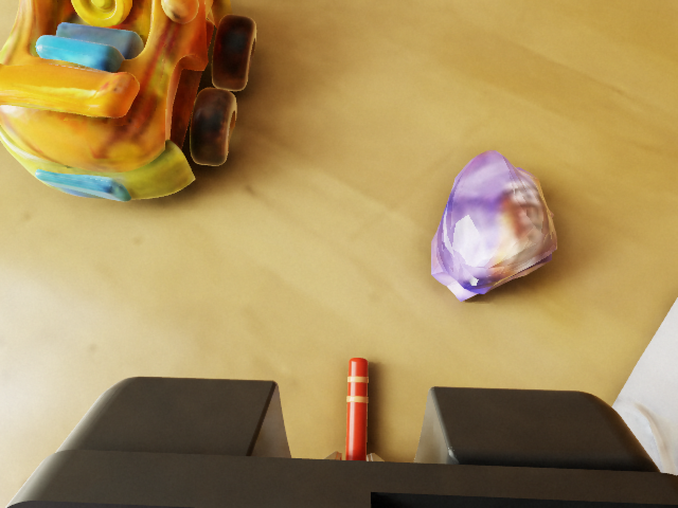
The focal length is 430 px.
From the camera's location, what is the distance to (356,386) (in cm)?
15.5

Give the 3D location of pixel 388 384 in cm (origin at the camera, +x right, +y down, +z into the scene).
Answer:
(1.8, 4.9, 16.2)

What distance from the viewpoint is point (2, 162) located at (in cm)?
20.2

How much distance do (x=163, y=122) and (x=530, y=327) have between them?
0.16 m

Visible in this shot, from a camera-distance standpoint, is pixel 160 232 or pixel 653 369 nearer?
pixel 653 369

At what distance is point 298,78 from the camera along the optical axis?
214 millimetres

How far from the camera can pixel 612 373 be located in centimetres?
16.1

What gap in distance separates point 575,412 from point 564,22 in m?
0.24

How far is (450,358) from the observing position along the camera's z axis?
165 millimetres

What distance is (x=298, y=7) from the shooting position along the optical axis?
0.756ft

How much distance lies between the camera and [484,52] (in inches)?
8.50

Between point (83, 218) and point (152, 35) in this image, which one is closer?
point (152, 35)

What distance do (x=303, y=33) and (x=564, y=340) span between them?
19.0 cm

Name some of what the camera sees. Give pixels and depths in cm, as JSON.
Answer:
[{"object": "red stick", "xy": [355, 364], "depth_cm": 15.8}]

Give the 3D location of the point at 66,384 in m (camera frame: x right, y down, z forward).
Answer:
(-0.105, 0.050, 0.166)

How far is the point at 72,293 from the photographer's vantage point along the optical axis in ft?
0.59

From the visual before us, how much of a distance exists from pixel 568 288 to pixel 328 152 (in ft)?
0.38
